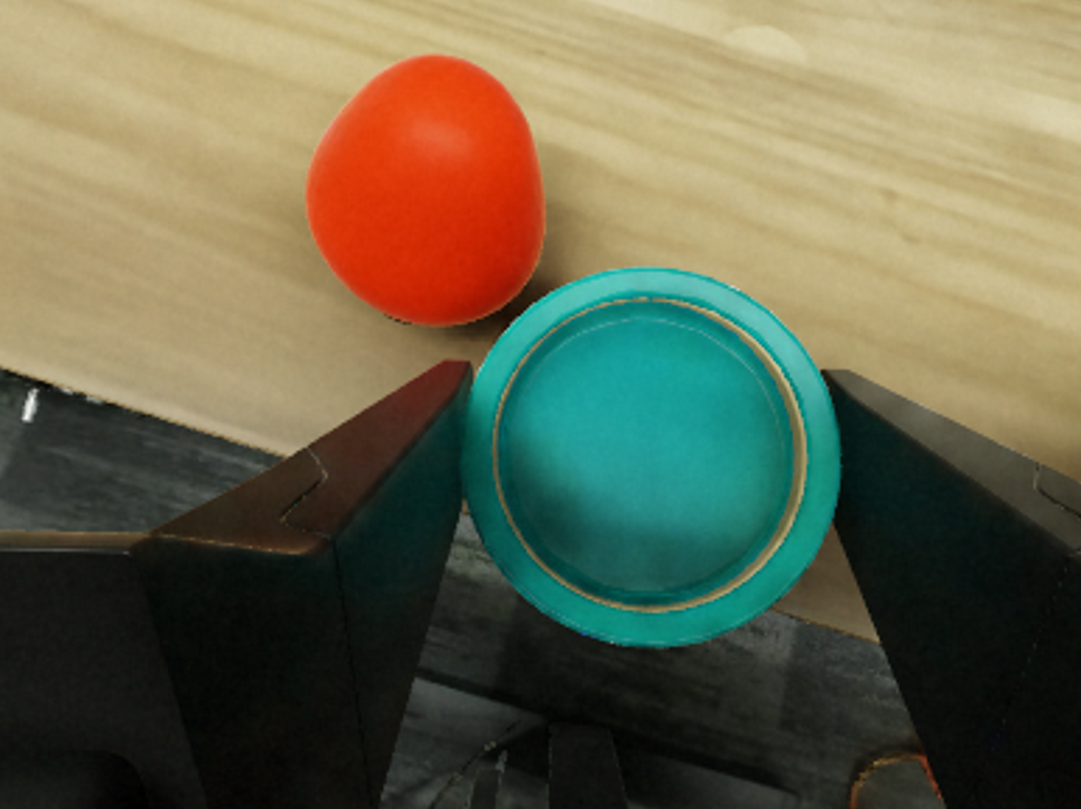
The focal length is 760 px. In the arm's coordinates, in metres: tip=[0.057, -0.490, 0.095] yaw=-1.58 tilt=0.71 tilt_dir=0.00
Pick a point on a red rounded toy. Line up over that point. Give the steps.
Red rounded toy: pixel (471, 208)
Where the gripper would land: (612, 434)
Gap right in the image ≈ -0.025 m
Gap up in the image ≈ 0.031 m
Image right, in the arm's axes = (cos(yaw), sin(yaw)) = (cos(-1.58), sin(-1.58)) = (-0.009, -1.000)
Image up, in the arm's axes = (-sin(yaw), cos(yaw)) = (1.000, -0.009)
Move = gap right · image right + gap up · image up = -0.025 · (-0.009, -1.000) + 0.031 · (1.000, -0.009) = (0.031, 0.025) m
New position = tip + move = (0.057, -0.490) + (0.031, 0.025) = (0.088, -0.465) m
Distance to move = √(0.031² + 0.025²) = 0.040 m
Lined up before moving (within 0.02 m)? 0.040 ≥ 0.02, so no
